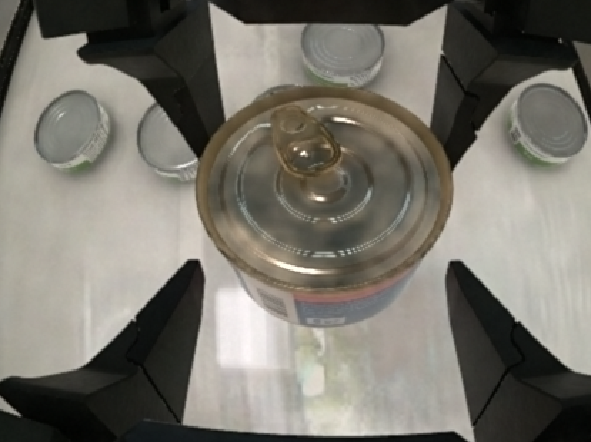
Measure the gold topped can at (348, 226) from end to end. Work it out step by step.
Real span ≈ 9.0 cm
Edge pixels: (263, 97), (396, 299)
Span in pixels = sqrt((396 - 263)^2 + (299 - 97)^2) = 242 px
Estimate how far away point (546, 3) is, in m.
0.099
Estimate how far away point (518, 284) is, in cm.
37.2
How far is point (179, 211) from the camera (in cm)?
38.9
